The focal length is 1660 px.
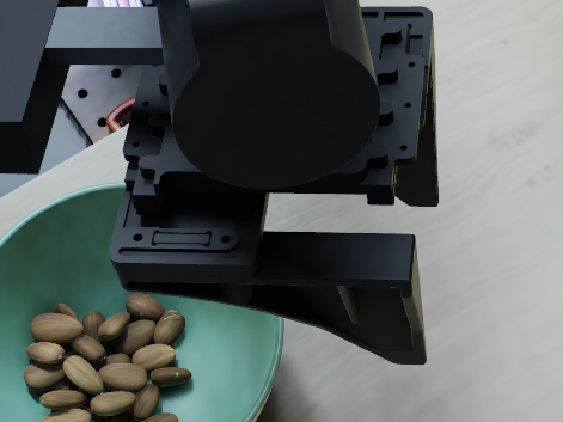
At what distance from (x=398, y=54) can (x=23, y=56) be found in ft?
0.43

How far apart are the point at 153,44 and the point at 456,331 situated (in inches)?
12.26

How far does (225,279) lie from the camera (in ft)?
1.81

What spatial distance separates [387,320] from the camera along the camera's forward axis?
0.59 meters

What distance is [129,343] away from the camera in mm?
807

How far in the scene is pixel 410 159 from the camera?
1.813 ft

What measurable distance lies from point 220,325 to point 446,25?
0.681 feet

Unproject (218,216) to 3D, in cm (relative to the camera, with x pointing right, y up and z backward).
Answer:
(-2.1, -0.2, -56.2)

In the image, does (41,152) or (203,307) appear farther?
(203,307)

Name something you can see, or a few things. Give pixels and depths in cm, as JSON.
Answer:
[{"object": "almond", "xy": [55, 353], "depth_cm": 78.9}]

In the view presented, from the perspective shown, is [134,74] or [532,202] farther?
[134,74]

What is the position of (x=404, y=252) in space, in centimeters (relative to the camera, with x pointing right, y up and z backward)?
(4.1, -1.4, -54.9)

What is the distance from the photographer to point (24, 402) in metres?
0.79

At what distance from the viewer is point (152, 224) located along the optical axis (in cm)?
56.4

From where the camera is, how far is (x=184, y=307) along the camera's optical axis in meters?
0.82

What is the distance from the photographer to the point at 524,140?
0.85 m

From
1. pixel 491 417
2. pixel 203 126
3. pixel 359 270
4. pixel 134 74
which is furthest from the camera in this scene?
pixel 134 74

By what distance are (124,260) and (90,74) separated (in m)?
0.53
